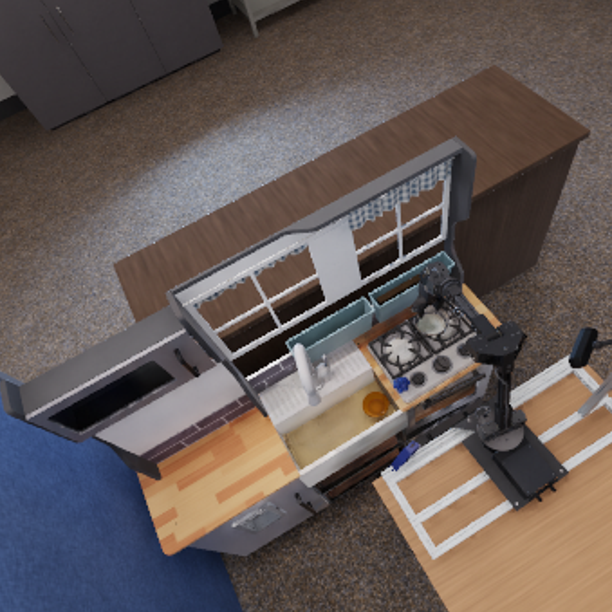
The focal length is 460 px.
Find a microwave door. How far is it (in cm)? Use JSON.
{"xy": [83, 414], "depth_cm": 89.7}
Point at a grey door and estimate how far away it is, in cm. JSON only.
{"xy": [266, 515], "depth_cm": 140.2}
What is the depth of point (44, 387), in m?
0.851
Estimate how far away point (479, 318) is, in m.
0.921
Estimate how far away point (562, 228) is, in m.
2.084
